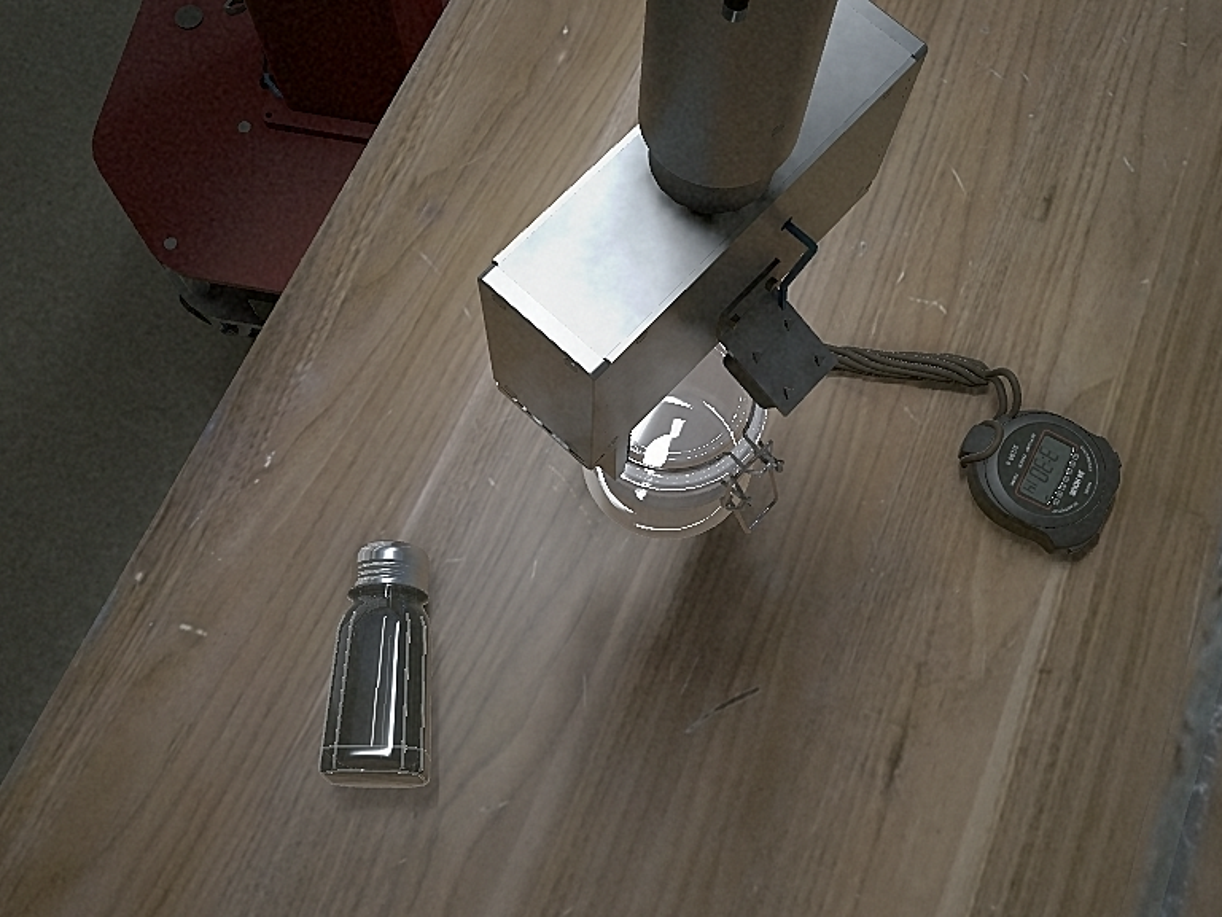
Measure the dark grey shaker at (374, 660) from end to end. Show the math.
True span ≈ 8.6 cm
Endpoints: (374, 583), (374, 788)
Apparent span = 788 − 583 = 205 px
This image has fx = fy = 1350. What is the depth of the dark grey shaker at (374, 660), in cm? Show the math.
Depth = focal length × true span / apparent span = 1350 × 8.6 / 205 = 56.6 cm
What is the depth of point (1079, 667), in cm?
60.2
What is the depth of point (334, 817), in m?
0.576
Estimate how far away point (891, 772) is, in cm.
58.5
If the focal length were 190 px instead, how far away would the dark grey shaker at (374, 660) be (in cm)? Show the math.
Depth = focal length × true span / apparent span = 190 × 8.6 / 205 = 8.0 cm
